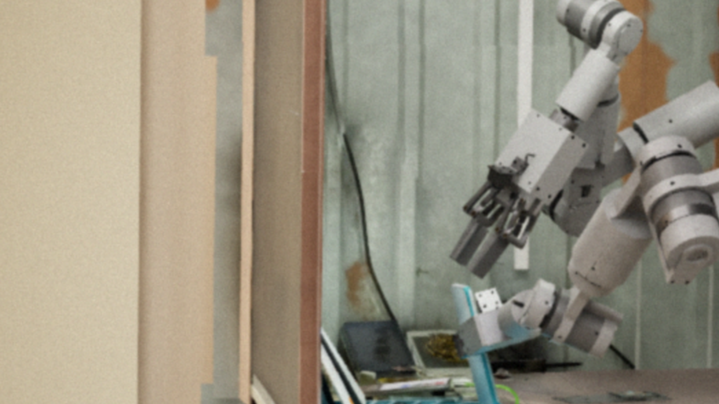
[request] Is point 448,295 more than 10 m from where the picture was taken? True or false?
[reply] False
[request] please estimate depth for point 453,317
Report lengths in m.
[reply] About 4.40 m
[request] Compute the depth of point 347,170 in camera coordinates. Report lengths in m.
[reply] About 4.34 m
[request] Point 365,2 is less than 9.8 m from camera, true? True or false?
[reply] True
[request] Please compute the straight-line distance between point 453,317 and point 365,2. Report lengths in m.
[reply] About 0.47 m
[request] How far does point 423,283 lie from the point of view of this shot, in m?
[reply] About 4.38 m
